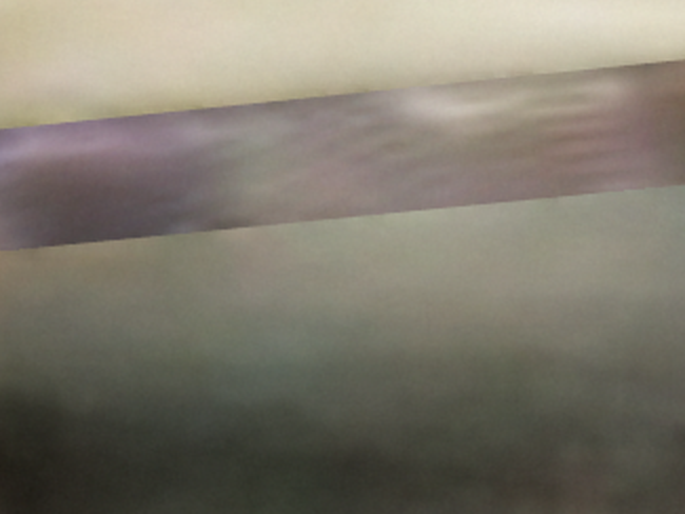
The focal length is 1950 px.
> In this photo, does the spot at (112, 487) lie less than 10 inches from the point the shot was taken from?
yes
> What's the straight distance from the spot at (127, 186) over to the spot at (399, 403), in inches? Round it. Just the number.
1
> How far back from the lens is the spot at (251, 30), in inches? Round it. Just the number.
5
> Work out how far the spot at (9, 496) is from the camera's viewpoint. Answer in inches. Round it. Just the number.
5
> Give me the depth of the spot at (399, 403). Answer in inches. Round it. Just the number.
5
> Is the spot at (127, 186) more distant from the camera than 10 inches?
no
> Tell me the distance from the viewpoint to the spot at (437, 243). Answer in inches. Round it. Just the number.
5
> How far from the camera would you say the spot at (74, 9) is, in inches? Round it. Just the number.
5
